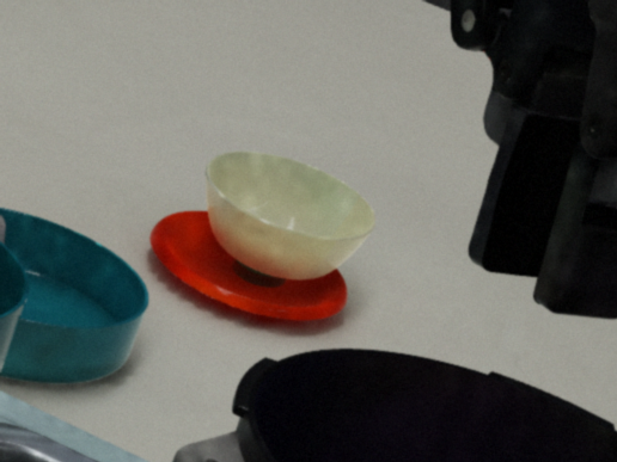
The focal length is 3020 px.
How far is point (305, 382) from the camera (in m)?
0.63
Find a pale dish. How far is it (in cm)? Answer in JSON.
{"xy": [245, 196], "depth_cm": 141.1}
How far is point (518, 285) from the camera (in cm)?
149.6
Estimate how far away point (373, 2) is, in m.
1.85
